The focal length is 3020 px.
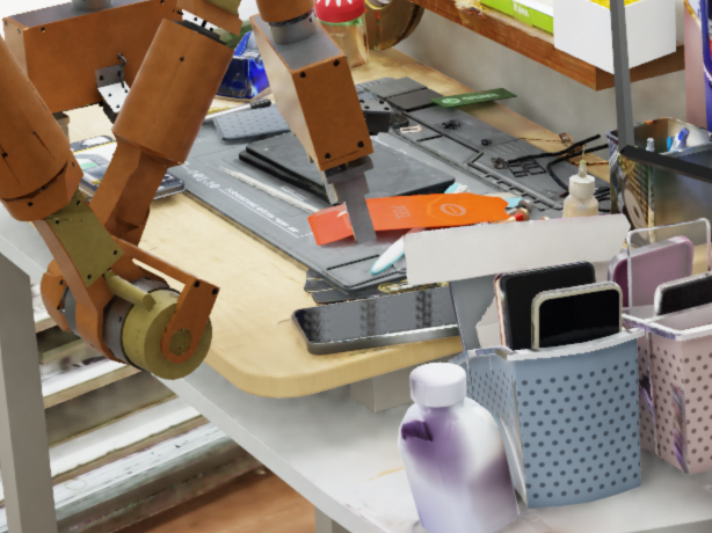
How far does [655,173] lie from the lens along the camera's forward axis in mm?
2482

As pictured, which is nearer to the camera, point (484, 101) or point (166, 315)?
point (166, 315)

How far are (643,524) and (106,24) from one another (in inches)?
29.37

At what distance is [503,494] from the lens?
2.219 m

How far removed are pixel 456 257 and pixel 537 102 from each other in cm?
58.7

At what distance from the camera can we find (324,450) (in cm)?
236.4

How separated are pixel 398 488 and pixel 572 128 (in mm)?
648

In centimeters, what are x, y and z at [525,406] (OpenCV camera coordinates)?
(12.5, 10.3, 221.5)

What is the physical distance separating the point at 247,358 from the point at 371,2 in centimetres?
76.6

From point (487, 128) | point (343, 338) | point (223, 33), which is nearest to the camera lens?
point (343, 338)

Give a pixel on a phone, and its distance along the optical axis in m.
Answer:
(559, 321), 2.196 m

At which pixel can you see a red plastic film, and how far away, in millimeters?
[487,209], 2585 millimeters

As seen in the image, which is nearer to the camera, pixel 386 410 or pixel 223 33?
pixel 386 410

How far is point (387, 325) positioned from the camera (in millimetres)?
2381

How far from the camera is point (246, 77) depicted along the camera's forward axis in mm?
2934

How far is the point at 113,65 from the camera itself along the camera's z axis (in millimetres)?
2686

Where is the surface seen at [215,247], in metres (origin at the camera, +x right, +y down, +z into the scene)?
(-0.121, -0.016, 2.587)

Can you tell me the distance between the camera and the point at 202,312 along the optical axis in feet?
7.069

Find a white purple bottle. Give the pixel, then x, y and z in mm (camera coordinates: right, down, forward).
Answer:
[476,494], at (87, 166, 2198)

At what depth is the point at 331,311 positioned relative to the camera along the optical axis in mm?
2414
